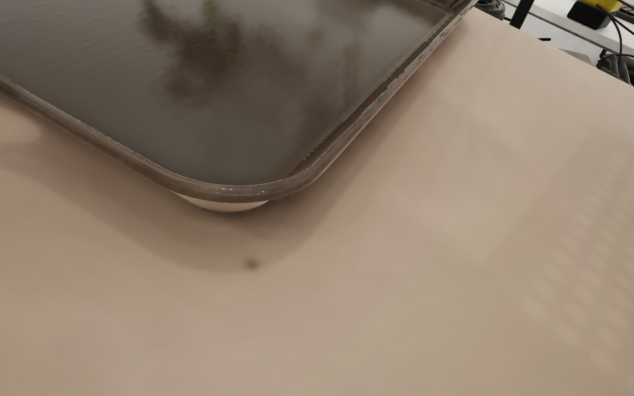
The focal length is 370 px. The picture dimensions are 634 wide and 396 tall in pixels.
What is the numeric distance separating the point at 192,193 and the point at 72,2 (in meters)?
0.18

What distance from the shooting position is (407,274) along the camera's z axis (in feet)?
0.43

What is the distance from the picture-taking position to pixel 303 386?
0.321 feet

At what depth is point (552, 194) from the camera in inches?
7.34

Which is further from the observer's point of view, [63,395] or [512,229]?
[512,229]

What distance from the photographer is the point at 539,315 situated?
130mm

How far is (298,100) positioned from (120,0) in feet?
0.43

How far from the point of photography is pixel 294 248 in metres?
0.13

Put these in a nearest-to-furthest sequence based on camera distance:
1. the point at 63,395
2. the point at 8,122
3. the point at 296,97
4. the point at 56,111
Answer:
the point at 63,395, the point at 56,111, the point at 8,122, the point at 296,97

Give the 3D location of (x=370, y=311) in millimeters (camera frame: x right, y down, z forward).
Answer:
(17, 36, 118)

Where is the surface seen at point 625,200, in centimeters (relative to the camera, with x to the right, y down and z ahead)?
(16.7, 0.1, 19.7)

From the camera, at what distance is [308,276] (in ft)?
0.40

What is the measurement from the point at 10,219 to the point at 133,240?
36mm

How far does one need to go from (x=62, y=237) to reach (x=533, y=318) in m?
0.16

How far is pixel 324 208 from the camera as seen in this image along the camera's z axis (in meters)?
0.15

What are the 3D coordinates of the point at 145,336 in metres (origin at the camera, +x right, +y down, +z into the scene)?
(-0.045, 0.036, 0.099)

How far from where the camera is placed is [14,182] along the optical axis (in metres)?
0.12

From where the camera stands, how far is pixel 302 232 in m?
0.14

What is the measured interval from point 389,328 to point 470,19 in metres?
0.38

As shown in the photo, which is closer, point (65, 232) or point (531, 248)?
point (65, 232)

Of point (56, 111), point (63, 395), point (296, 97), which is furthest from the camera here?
point (296, 97)

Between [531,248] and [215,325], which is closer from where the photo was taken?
[215,325]

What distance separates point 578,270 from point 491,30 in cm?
30.7
